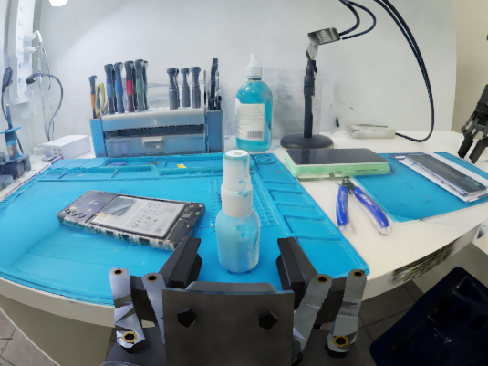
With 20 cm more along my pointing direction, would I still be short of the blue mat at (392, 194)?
No.
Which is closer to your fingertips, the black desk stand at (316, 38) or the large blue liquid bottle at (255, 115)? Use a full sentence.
The hand is nearer to either the black desk stand at (316, 38) or the large blue liquid bottle at (255, 115), and that one is the large blue liquid bottle.
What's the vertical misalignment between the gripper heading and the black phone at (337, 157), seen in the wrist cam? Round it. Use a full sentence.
To bring the jaws onto the black phone at (337, 157) vertically in the wrist view, the gripper should travel 5 cm up.
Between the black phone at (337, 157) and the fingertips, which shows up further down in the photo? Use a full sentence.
The fingertips are further down in the photo.
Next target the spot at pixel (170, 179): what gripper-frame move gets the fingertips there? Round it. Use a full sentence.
To land the fingertips on the spot at pixel (170, 179), translate the gripper 10 cm left, 2 cm up and 16 cm forward.
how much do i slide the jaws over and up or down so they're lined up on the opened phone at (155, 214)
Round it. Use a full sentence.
The sideways and vertical offset from the gripper's axis to the opened phone at (155, 214) is 9 cm left and 0 cm up.
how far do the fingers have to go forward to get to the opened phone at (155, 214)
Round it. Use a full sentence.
The axial distance from the jaws to the opened phone at (155, 214) is 6 cm.
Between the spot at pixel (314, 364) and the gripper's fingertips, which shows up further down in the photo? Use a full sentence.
In the photo, the spot at pixel (314, 364) appears further down.
